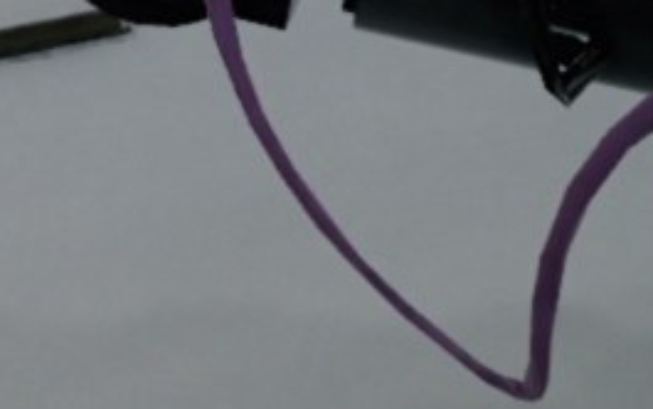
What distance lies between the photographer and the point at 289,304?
5.545ft

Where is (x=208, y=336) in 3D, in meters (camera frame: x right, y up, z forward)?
(-0.032, -0.035, 1.680)

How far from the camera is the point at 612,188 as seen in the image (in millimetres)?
1725

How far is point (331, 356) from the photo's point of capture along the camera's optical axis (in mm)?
1659

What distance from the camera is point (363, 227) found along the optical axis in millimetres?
1726

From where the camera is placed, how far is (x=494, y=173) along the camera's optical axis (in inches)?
68.70

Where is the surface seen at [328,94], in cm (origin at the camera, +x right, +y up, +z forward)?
(0.1, 3.2, 180.9)

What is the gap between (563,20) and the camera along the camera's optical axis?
1.523m

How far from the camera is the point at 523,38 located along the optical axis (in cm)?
151.6

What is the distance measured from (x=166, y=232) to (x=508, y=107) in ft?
0.365

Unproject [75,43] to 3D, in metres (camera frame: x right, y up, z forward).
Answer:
(-0.075, 0.048, 1.866)

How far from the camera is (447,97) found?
179.6cm

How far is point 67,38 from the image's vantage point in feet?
6.129
